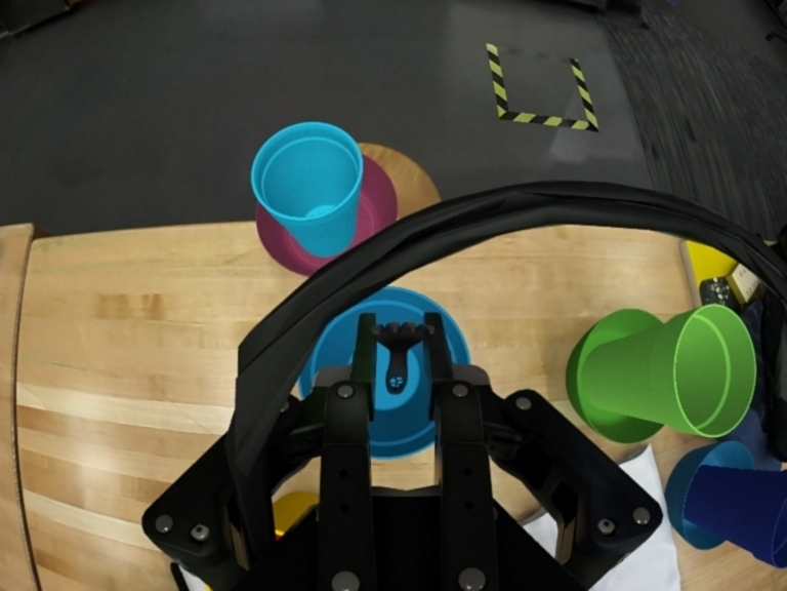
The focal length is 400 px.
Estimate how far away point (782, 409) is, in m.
0.294
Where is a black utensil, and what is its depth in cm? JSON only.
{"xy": [407, 335], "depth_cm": 17.6}
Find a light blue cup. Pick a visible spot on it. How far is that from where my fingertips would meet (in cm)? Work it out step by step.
Where the fingertips would meet: pixel (401, 333), depth ~ 16.0 cm
Light blue cup: pixel (291, 182), depth ~ 30.9 cm
Ahead = object depth - fingertip depth = 30.9 - 16.0 = 14.9 cm
Right of the fingertips ~ -8.5 cm
Down from the fingertips ~ -10.6 cm
Distance = sqrt(ahead**2 + right**2 + down**2) = sqrt(14.9**2 + (-8.5)**2 + (-10.6)**2) = 20.2 cm
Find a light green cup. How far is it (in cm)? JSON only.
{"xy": [658, 366], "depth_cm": 21.8}
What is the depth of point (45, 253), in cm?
35.8
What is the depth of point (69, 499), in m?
0.305
